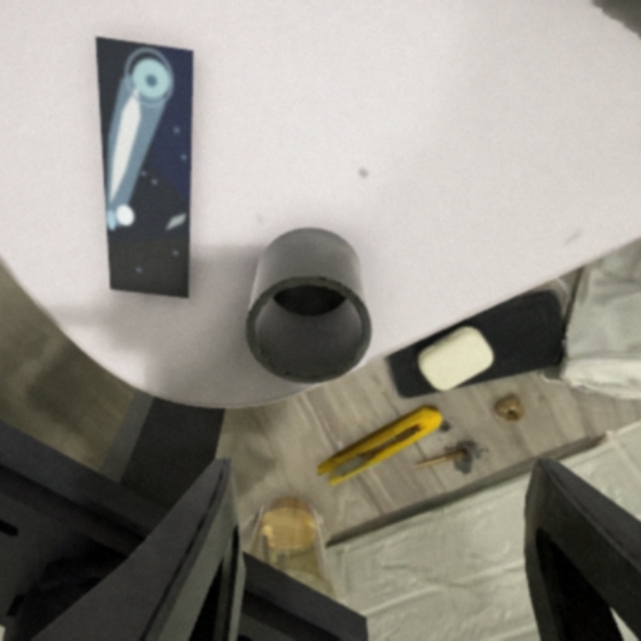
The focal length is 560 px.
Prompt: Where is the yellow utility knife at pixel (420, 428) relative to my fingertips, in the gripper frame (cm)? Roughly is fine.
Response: Right by 8 cm, then down by 27 cm, then forward by 33 cm

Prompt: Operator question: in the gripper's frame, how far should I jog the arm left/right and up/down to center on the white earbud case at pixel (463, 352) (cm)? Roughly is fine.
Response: Right by 11 cm, then down by 18 cm

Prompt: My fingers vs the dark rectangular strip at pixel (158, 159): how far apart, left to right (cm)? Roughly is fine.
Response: Left by 6 cm

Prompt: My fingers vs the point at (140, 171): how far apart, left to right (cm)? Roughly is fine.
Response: Left by 6 cm

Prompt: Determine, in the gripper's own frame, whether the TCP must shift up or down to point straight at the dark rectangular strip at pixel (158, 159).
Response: Up

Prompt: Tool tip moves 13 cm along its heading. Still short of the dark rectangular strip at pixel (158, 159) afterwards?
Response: No

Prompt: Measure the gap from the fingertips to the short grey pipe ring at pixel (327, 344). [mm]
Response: 66 mm

